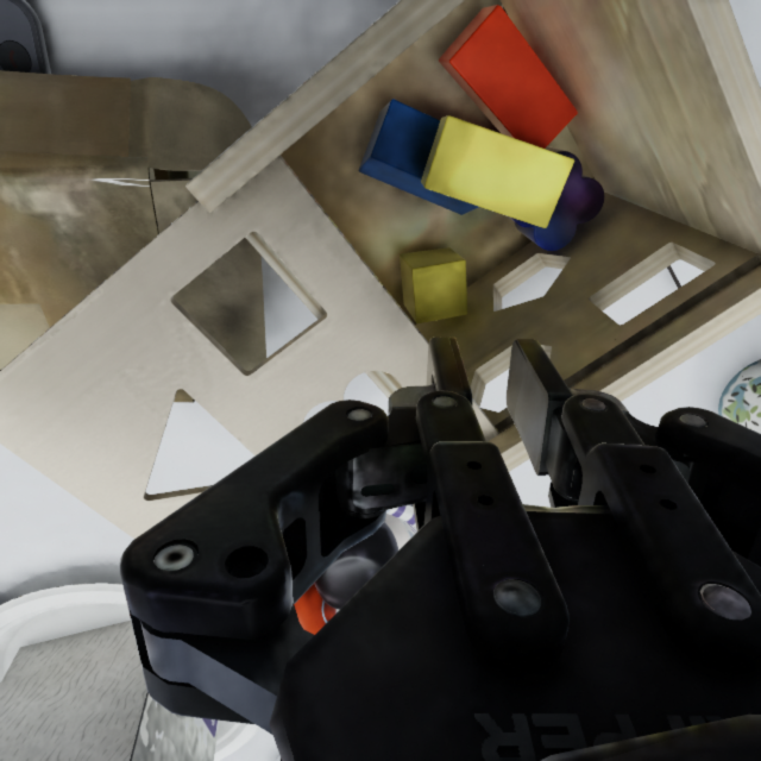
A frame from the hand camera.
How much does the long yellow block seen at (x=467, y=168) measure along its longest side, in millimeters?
56mm
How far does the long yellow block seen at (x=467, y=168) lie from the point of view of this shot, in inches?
9.3in
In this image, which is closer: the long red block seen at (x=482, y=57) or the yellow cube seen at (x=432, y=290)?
the long red block
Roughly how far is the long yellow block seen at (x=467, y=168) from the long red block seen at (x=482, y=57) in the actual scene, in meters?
0.049m
